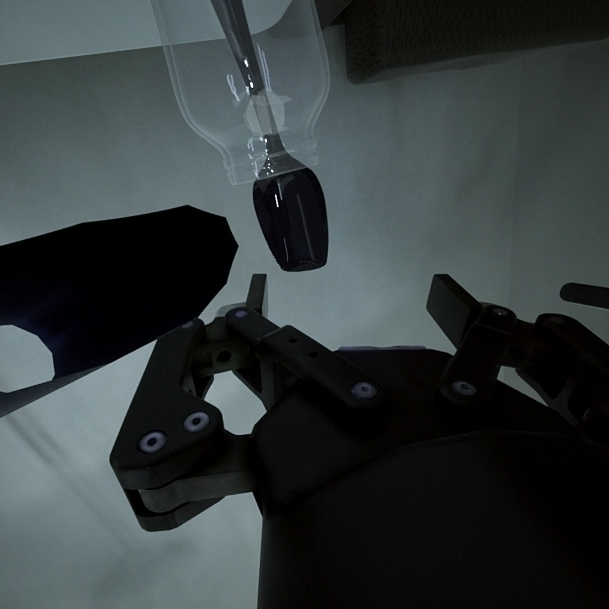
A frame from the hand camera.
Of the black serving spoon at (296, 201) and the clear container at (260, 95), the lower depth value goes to the clear container.
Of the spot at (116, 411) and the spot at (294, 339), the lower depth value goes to the spot at (294, 339).
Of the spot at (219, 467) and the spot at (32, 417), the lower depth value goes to the spot at (219, 467).
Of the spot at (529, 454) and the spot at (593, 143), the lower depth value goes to the spot at (529, 454).
